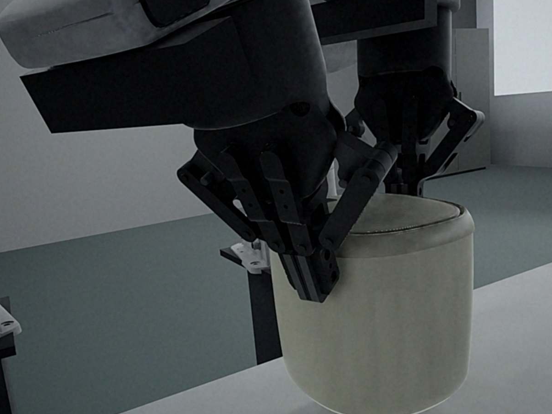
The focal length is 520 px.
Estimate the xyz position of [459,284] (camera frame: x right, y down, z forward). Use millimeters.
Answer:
(117, 50, 332)

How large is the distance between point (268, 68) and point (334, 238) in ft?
0.31

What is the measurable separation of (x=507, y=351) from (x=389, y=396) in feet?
0.68

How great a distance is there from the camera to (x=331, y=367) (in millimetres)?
331

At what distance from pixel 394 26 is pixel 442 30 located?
6.3cm

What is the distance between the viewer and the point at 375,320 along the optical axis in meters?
0.31

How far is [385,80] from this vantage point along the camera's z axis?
42.6 cm

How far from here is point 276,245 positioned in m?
0.28

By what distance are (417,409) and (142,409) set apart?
23.0 centimetres

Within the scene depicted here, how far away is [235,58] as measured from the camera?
0.553ft

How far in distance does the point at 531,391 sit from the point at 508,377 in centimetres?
2.5

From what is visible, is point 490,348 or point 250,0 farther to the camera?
point 490,348

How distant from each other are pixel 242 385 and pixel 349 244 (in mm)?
215

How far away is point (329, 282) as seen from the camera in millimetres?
292

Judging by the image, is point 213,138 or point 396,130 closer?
point 213,138

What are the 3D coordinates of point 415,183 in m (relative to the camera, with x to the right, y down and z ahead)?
(0.115, -0.020, 0.425)

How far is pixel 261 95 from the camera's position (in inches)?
8.34

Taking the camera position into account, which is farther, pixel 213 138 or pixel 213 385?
pixel 213 385

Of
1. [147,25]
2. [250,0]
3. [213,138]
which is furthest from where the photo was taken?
[213,138]

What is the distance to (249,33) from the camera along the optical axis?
0.657 feet

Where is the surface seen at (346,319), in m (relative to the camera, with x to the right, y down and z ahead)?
(0.043, 0.069, 0.316)

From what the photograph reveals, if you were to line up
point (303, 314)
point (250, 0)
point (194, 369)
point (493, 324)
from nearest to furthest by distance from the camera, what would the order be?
point (250, 0) → point (303, 314) → point (493, 324) → point (194, 369)

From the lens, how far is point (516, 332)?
0.51 meters
